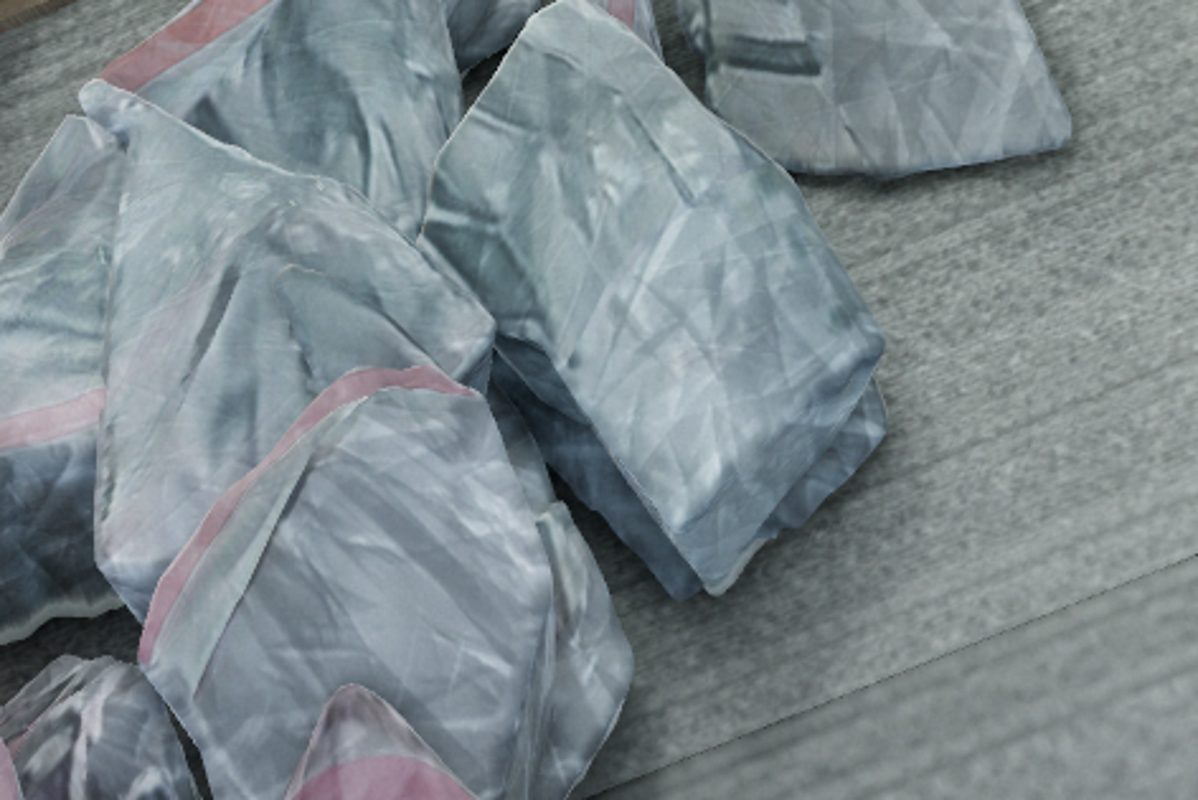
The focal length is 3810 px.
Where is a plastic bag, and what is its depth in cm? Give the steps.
Position in the image: (346, 562)
Endpoints: (142, 669), (550, 574)
Span in the image = sqrt((550 - 142)^2 + (669 - 574)^2) = 419 px
Physical span ≈ 24.3 cm
Distance = focal length * physical span / span in the image = 3810 * 24.3 / 419 = 221.0 cm
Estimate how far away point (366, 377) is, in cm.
224.5
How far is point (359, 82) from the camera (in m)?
2.475
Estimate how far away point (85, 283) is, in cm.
239.8
